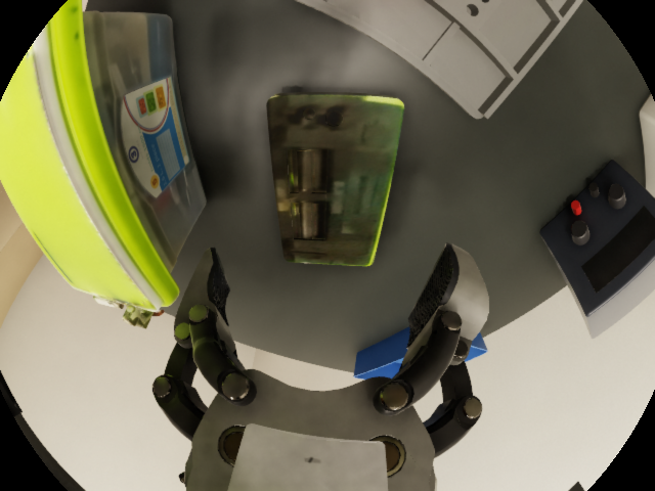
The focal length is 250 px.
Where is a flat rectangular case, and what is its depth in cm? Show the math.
Position in the image: (317, 184)
Edges: (273, 179), (391, 179)
Apparent span = 391 - 273 = 118 px
Real span ~ 7.8 cm
Distance from the camera = focal length * real span / apparent span = 250 * 7.8 / 118 = 16.5 cm
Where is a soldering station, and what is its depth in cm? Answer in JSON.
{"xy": [587, 250], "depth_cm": 13.0}
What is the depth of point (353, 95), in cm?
11.7
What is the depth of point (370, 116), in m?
0.125
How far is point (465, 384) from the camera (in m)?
0.073
